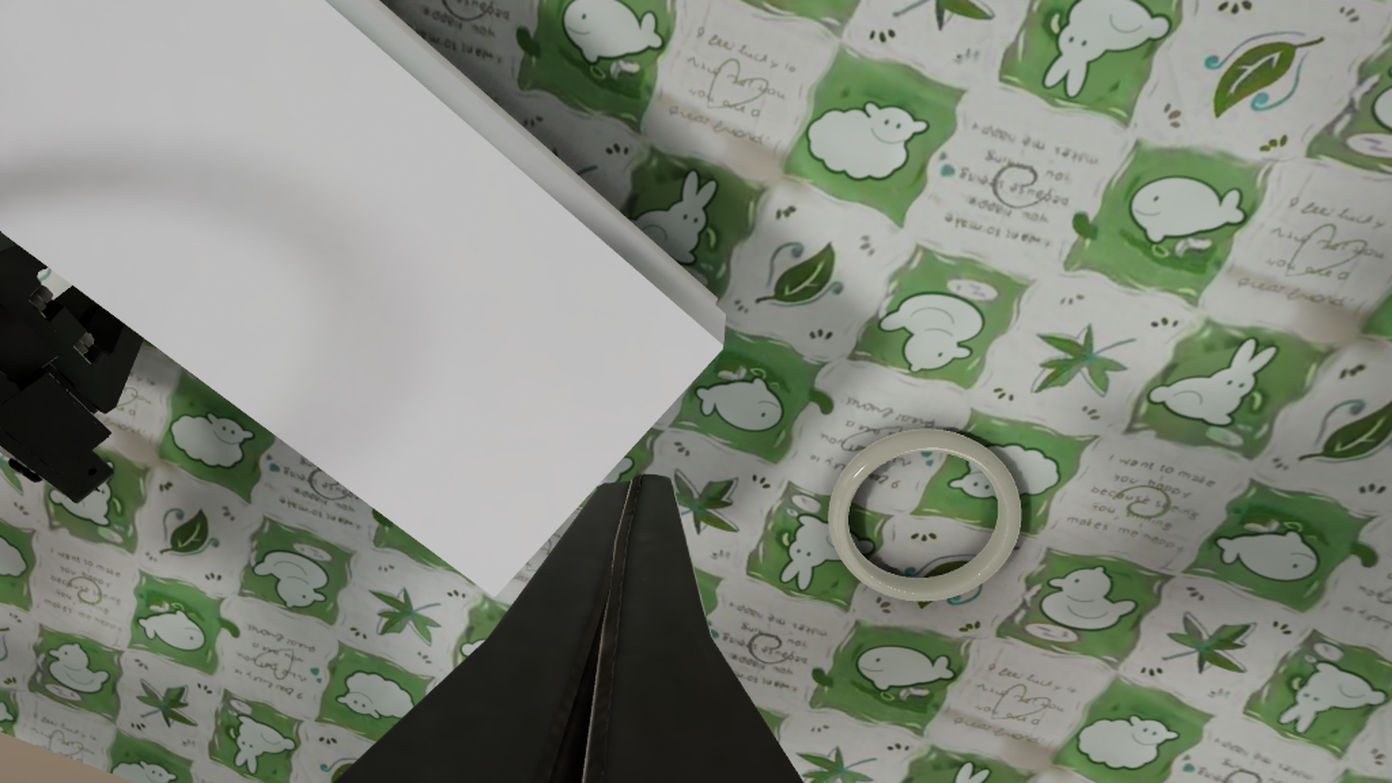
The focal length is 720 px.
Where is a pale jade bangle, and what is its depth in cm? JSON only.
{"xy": [869, 572], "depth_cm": 27.2}
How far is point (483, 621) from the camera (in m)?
0.312
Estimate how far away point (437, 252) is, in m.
0.175
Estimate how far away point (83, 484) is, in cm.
22.0
